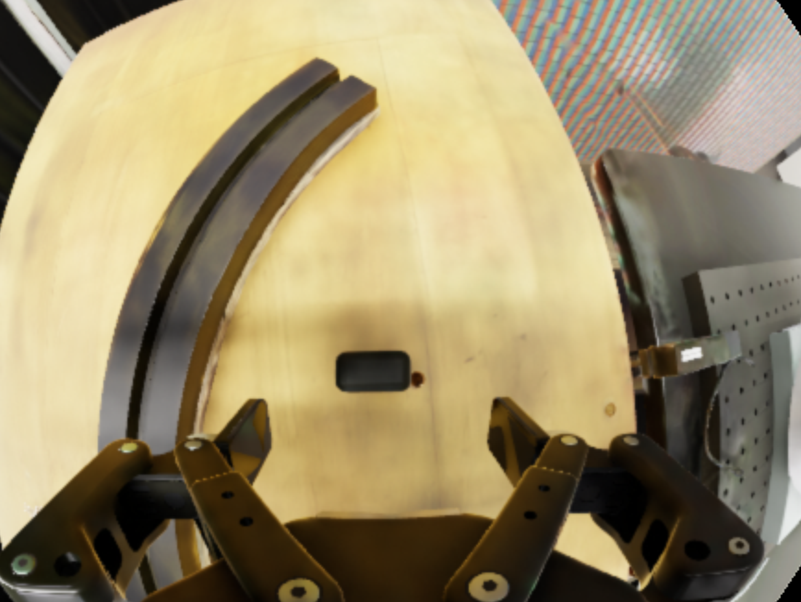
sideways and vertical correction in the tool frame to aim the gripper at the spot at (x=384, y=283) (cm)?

0.5 cm to the right / 4.5 cm up

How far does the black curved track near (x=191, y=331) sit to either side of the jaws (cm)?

10.0 cm to the left

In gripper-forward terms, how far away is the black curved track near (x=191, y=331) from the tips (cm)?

3.6 cm

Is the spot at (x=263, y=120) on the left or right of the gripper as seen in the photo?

left

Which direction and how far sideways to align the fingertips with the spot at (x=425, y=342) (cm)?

2.8 cm to the right

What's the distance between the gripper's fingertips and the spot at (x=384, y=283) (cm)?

8.8 cm

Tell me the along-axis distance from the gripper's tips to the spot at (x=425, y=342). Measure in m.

0.063 m

